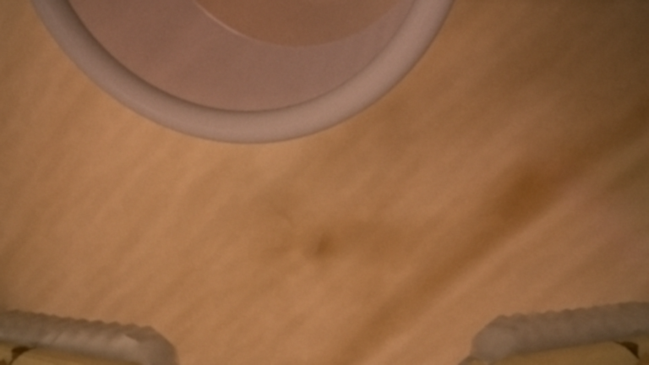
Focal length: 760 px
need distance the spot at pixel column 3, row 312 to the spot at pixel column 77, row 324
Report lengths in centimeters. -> 3.7 cm
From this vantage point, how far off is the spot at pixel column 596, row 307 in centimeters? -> 15.9 cm
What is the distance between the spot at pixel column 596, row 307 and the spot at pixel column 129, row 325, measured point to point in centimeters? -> 9.5 cm
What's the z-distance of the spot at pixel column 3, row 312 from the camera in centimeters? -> 17.2 cm
